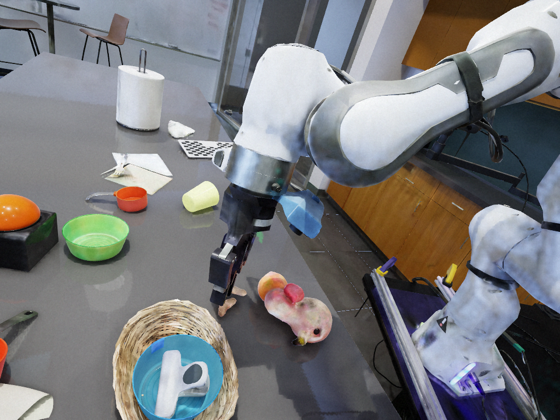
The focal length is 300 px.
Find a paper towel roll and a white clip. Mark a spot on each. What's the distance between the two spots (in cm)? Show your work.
Paper towel roll: at (131, 103), depth ~ 119.7 cm
White clip: at (195, 374), depth ~ 41.8 cm
Offset across the image ~ 79.7 cm
Depth offset = 119.7 - 41.8 = 77.9 cm
Total distance = sqrt(offset across the image**2 + depth offset**2) = sqrt(79.7**2 + 77.9**2) = 111.4 cm
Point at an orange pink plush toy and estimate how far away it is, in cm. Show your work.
Position in the image: (285, 306)
Edge pixels: (270, 271), (320, 340)
Apparent size = sqrt((320 - 270)**2 + (340 - 271)**2) = 85 px
Actual size ~ 16.9 cm
Depth = focal length * actual size / apparent size = 300 * 16.9 / 85 = 59.6 cm
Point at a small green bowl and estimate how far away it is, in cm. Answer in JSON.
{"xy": [100, 238], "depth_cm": 67.7}
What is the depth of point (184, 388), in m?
0.42
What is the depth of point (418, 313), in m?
0.88
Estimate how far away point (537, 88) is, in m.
0.33
